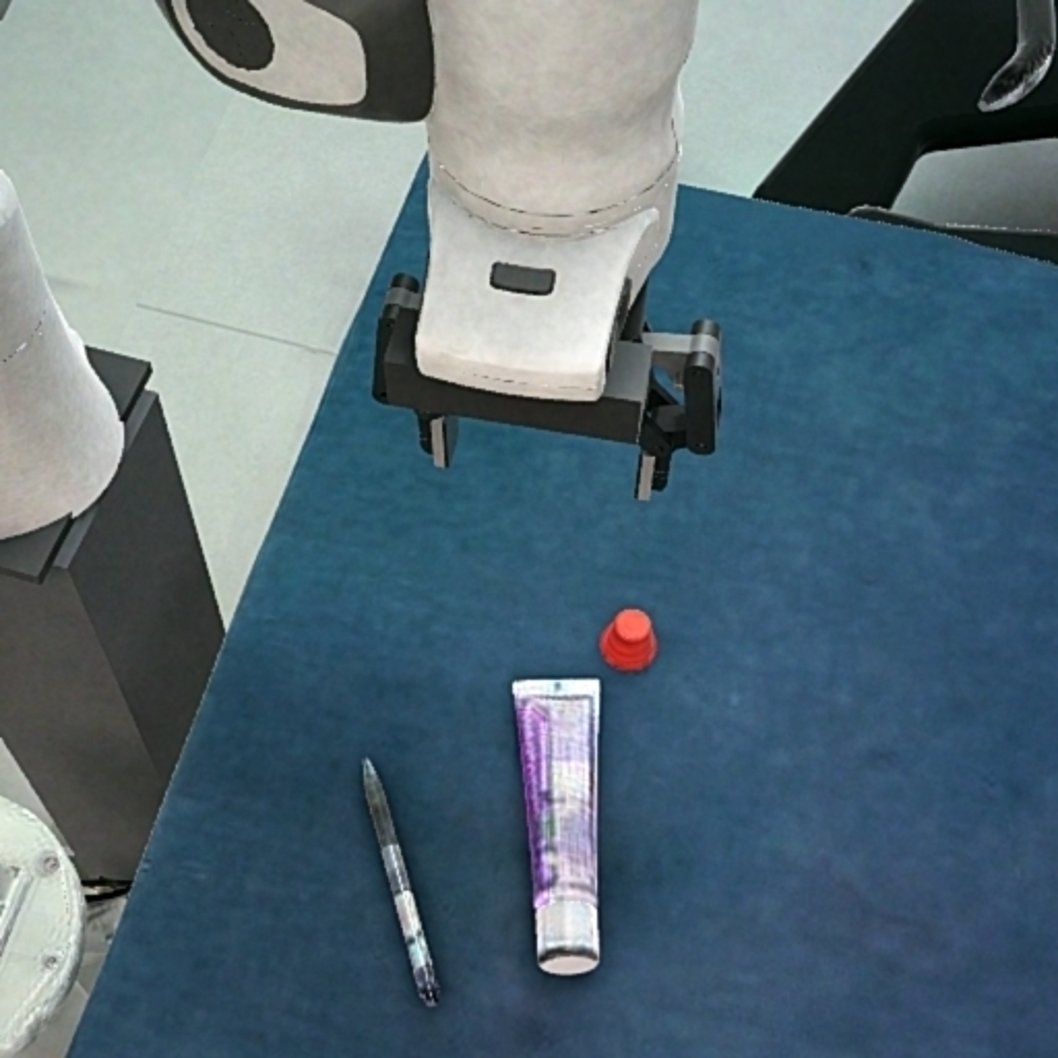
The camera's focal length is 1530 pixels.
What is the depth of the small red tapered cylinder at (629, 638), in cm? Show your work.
Physical size ≈ 3.8 cm
Opposite edges: (629, 610), (629, 671)
Size in pixels = 671 − 610 = 61 px
Distance from the camera = focal length × physical size ÷ size in pixels = 1530 × 3.8 ÷ 61 = 95.3 cm
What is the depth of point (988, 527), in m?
0.969
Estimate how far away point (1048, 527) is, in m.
0.971
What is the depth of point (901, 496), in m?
0.979
